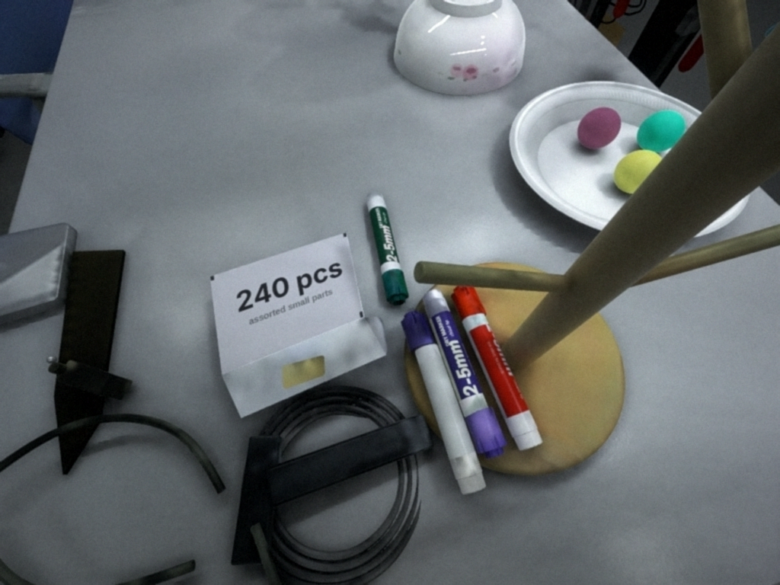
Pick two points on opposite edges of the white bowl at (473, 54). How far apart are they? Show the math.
Actual size ≈ 16.2 cm
Edge pixels: (395, 47), (524, 47)
Apparent size = 524 - 395 = 129 px
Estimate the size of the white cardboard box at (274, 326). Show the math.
Actual size ≈ 10.9 cm
Edge pixels: (218, 350), (359, 292)
Apparent size = √((359 - 218)² + (350 - 292)²) = 152 px
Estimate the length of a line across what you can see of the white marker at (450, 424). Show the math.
Actual size ≈ 12.4 cm
Edge pixels: (410, 312), (475, 491)
Apparent size = √((475 - 410)² + (491 - 312)²) = 190 px
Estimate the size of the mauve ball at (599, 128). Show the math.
Actual size ≈ 3.9 cm
Edge pixels: (585, 114), (612, 141)
Apparent size = √((612 - 585)² + (141 - 114)²) = 38 px
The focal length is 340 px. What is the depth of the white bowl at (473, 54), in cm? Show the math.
Distance = focal length · actual size / apparent size = 340 · 16.2 / 129 = 42.7 cm
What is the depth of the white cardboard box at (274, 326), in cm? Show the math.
Distance = focal length · actual size / apparent size = 340 · 10.9 / 152 = 24.4 cm
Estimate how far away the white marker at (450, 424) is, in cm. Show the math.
Distance = focal length · actual size / apparent size = 340 · 12.4 / 190 = 22.2 cm
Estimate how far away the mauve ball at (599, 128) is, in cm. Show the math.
Distance = focal length · actual size / apparent size = 340 · 3.9 / 38 = 34.9 cm
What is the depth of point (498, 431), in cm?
22.4
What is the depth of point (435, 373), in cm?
24.2
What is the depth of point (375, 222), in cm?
32.6
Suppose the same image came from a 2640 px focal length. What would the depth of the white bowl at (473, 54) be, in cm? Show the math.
Distance = focal length · actual size / apparent size = 2640 · 16.2 / 129 = 331.5 cm
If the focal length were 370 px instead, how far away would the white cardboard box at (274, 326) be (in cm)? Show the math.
Distance = focal length · actual size / apparent size = 370 · 10.9 / 152 = 26.5 cm
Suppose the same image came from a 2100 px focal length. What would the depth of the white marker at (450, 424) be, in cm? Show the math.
Distance = focal length · actual size / apparent size = 2100 · 12.4 / 190 = 137.1 cm
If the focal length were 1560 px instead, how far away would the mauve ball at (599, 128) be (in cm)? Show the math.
Distance = focal length · actual size / apparent size = 1560 · 3.9 / 38 = 160.1 cm
